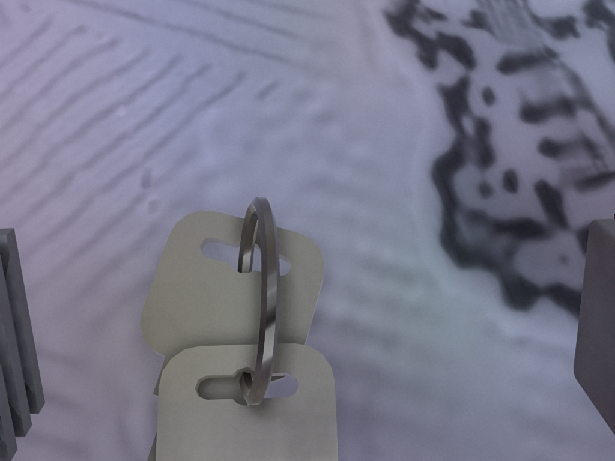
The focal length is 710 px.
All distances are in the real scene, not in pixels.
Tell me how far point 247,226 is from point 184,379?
0.069 feet

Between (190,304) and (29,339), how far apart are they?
0.025 m

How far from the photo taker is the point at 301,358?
90 millimetres

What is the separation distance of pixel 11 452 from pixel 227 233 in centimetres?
4.1

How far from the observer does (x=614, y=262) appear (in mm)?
66

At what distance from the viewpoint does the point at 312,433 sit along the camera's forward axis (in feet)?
0.285

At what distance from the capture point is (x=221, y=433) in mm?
87

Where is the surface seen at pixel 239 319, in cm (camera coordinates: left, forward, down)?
(0.9, 9.4, 1.2)

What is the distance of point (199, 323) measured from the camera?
0.094 metres

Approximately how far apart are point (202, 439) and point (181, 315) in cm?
1.7

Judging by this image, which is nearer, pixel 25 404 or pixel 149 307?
pixel 25 404

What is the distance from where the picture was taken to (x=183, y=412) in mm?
88

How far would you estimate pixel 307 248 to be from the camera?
0.319 ft

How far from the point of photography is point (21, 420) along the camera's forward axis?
70 millimetres

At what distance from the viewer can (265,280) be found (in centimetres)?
7.5

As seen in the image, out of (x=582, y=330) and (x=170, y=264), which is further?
(x=170, y=264)

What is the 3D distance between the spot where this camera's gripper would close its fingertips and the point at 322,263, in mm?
23

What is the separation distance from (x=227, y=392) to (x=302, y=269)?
0.062 ft

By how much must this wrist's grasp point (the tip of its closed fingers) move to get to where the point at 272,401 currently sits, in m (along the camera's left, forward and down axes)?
(0.004, 0.014, 0.013)

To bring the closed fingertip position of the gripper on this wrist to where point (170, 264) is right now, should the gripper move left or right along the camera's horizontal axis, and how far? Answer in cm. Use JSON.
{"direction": "left", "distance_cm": 1.8}

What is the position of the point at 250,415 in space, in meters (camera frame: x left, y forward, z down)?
(0.007, 0.088, 0.023)

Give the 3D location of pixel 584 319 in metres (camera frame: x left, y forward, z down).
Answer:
(-0.029, 0.073, 0.009)

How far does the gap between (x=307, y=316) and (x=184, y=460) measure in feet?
0.077

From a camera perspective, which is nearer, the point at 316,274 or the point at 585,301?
the point at 585,301
